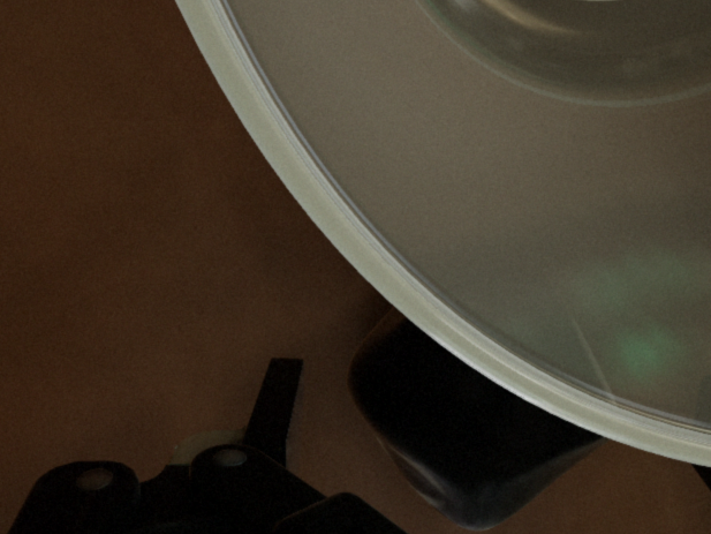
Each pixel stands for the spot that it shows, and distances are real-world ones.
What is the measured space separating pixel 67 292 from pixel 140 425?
0.141 ft

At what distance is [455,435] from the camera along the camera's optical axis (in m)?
0.143

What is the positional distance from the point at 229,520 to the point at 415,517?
0.429 feet

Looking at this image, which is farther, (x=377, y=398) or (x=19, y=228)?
(x=19, y=228)

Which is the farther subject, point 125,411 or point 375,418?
point 125,411

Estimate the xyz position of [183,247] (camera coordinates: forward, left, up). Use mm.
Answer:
(192, 43, 5)

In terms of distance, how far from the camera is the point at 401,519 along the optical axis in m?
0.224

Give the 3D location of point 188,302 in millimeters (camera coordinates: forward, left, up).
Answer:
(198, 43, -10)

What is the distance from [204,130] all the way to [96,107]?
25mm

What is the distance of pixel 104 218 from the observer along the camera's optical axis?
190 millimetres

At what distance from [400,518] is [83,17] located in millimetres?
158

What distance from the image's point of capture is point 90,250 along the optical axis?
7.62 inches

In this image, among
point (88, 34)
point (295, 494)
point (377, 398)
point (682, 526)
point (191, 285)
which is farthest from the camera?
point (682, 526)

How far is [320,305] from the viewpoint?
0.644 feet

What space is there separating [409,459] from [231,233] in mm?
74

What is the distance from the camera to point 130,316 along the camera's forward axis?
20.0cm

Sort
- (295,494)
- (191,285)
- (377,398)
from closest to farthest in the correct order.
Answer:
1. (295,494)
2. (377,398)
3. (191,285)

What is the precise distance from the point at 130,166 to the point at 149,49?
0.092 feet

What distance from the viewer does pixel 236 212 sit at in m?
0.188

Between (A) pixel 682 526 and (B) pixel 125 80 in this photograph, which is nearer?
(B) pixel 125 80

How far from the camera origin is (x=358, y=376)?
157mm

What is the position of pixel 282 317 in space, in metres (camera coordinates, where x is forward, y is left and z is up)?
(0.198, 0.019, -0.014)

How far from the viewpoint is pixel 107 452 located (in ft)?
0.716
